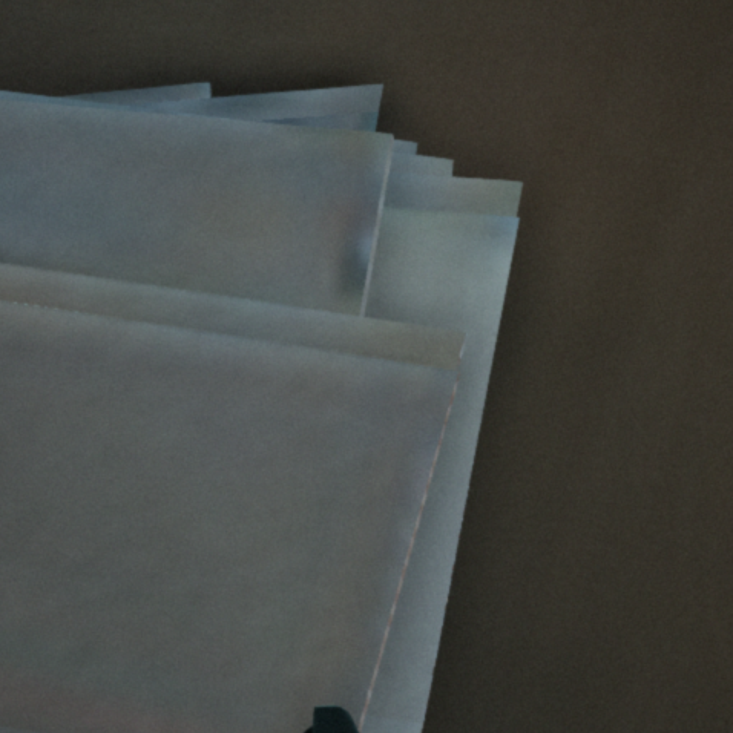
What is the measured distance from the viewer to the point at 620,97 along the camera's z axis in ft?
0.664

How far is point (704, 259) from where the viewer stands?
20.3 cm

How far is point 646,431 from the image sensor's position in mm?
203

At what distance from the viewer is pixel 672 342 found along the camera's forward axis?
0.203 meters

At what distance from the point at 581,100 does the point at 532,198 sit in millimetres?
20

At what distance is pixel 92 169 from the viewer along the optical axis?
5.64 inches

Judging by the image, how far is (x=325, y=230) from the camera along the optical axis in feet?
0.452

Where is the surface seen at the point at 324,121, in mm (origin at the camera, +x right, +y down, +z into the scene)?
(-7, -42, 188)

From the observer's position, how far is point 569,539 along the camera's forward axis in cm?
20.2

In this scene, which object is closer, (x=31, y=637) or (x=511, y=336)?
(x=31, y=637)

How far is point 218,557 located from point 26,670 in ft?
0.096

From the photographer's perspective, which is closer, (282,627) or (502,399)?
(282,627)

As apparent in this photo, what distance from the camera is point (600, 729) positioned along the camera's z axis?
0.664ft

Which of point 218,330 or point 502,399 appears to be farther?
point 502,399

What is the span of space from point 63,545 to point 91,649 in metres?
0.013

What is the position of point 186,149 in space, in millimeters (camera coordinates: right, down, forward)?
(-24, -28, 141)

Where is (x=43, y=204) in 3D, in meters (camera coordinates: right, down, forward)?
(-0.043, -0.022, 0.144)

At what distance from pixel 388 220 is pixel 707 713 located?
4.58 inches

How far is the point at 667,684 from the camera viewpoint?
7.99 inches

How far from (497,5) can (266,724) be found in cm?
13.6

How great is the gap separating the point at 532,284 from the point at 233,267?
79 mm
